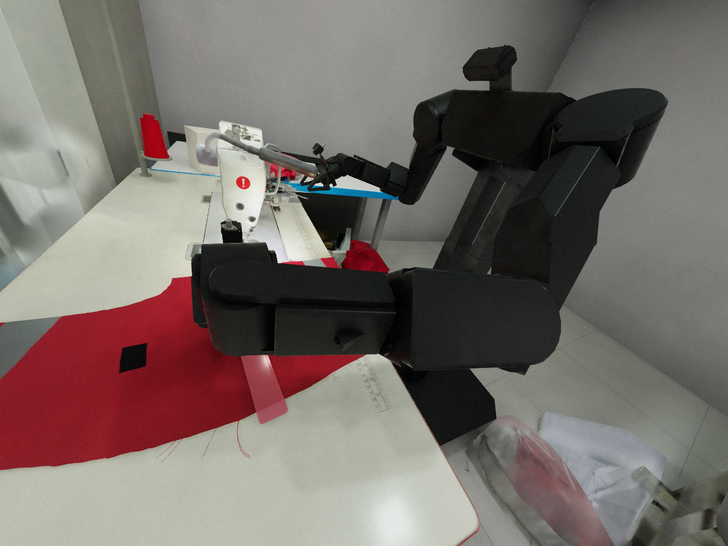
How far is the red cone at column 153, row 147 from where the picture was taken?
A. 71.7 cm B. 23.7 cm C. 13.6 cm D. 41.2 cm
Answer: A
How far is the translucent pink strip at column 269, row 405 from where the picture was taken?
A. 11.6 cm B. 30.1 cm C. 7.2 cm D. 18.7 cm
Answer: B
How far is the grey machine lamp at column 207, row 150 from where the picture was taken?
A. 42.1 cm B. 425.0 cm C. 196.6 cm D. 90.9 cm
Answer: A
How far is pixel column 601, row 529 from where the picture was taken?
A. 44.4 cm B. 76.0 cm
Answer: B
